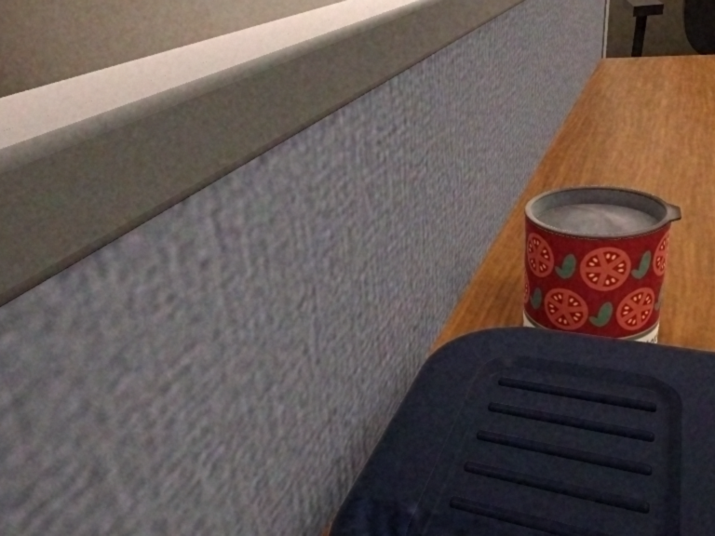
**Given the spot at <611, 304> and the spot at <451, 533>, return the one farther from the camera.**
the spot at <611, 304>

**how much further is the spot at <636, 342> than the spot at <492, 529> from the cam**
0.071 meters

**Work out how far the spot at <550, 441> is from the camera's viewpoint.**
0.224 meters

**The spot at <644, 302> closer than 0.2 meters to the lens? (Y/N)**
N

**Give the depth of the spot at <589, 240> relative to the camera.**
0.287 meters

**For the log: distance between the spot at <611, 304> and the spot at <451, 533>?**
0.147 meters

